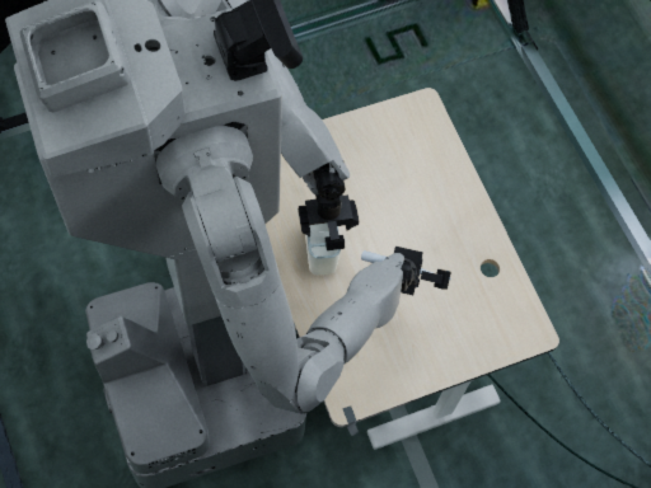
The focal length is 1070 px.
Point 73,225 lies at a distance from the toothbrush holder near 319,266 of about 0.91 m.
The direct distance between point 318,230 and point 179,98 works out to 1.17 m.
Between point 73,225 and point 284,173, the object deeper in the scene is point 284,173.
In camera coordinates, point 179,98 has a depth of 1.58 m.
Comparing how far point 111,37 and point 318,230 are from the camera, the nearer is point 111,37.
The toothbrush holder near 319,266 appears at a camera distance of 2.61 m.
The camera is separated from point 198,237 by 1.64 m.
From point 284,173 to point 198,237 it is 1.16 m.
